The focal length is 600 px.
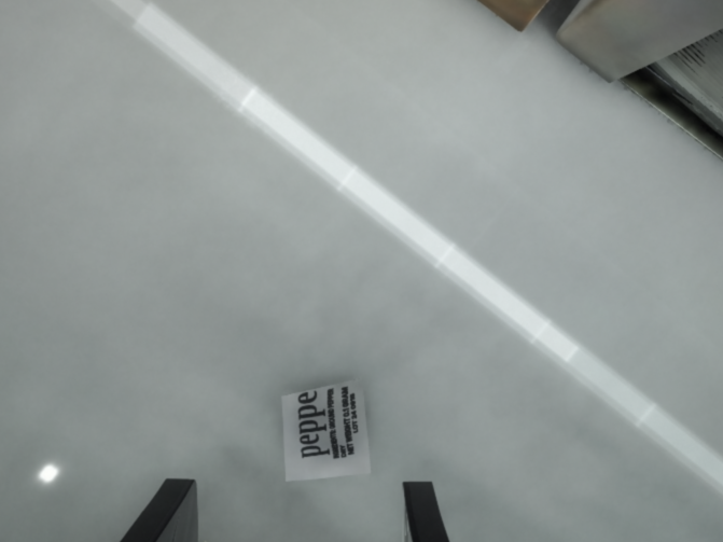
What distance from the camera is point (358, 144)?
0.172m

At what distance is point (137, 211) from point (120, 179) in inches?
0.41

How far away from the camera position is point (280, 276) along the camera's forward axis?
17.6 centimetres

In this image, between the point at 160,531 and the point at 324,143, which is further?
the point at 324,143

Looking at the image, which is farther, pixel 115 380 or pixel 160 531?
pixel 115 380

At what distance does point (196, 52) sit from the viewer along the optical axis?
0.558 feet

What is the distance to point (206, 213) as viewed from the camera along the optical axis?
175 millimetres

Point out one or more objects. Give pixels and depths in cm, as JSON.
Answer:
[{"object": "small printed square", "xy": [316, 431], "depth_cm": 17.7}]

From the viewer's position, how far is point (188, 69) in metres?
0.171

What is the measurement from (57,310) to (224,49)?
0.091 metres

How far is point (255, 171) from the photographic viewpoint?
0.173 meters

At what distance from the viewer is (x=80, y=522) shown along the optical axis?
0.609 ft

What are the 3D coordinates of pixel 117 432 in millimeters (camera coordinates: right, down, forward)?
(-74, 49, 182)

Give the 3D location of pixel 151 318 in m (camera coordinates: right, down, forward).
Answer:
(-0.063, 0.014, 0.178)

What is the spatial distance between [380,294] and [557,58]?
0.275ft

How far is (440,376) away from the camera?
179mm

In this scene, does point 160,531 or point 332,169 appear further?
point 332,169
